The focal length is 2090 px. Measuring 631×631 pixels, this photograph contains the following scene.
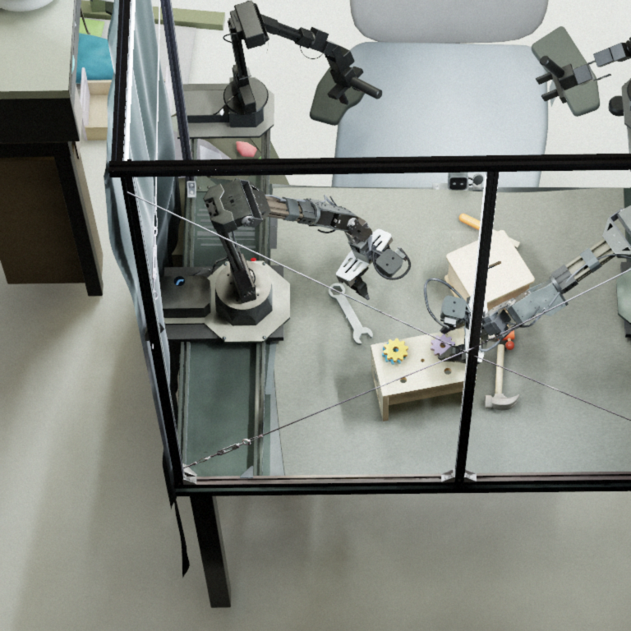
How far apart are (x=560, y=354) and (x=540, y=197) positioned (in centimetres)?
40.8

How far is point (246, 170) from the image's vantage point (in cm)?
337.3

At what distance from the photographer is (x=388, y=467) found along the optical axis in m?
4.523

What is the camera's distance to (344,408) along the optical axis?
4.592 meters

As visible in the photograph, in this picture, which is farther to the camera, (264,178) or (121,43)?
(264,178)

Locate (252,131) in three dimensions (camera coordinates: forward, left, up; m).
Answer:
(4.908, 0.147, 0.433)

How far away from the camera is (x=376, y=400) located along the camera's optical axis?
459.9cm

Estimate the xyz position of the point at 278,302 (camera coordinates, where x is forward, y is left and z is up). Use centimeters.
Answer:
(468.0, 8.2, 2.8)

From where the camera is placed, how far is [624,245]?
14.026 feet

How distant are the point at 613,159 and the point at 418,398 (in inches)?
49.30

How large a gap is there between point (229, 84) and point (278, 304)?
22.40 inches

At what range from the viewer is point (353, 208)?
4.833 m

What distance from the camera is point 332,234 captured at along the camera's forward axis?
4801mm

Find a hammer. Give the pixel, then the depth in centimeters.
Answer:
(498, 404), 455.8 centimeters

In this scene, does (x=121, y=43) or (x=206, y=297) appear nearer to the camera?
(x=121, y=43)

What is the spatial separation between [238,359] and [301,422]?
0.212 meters

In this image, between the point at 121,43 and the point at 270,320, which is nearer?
the point at 121,43

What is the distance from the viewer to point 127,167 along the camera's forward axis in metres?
3.382

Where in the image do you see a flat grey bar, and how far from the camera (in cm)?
(358, 333), 466.7 cm
